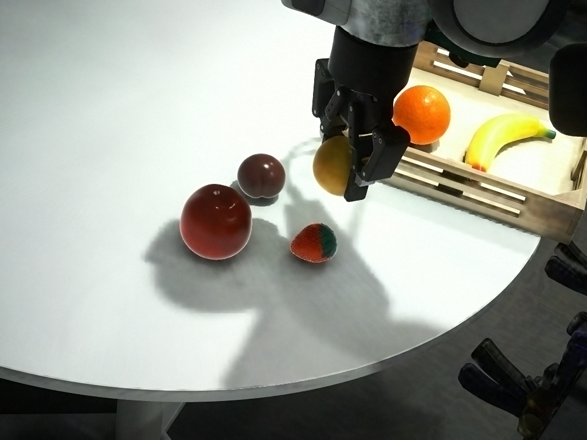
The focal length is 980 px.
[request] does the yellow fruit near <333, 179> sit further than 18 inches away from the lens
Yes or no?
[reply] Yes
[request] Estimate how far the yellow banana near <499, 127> lies from the spot at pixel <375, 146> in the physical scene. Answer in a sentence.
[reply] I get 15 inches.
[request] What's the additional depth of the yellow banana near <499, 127> compared with the large red fruit near <207, 220>? Tell me briefly.
[reply] Roughly 10 inches.
[request] What depth would a depth sensor at the camera report for the plum near <265, 168>? Answer in a sentence.
[reply] The plum near <265, 168> sits about 42 inches away.
[request] Which sits closer to the camera, the red strawberry near <325, 245> or the spot at pixel <575, 120>, in this frame? Answer in a sentence.
[reply] Pretty sure it's the spot at pixel <575, 120>.
[request] Let me know whether the spot at pixel <375, 146> is farther from the camera than 10 inches. Yes or no?
[reply] Yes
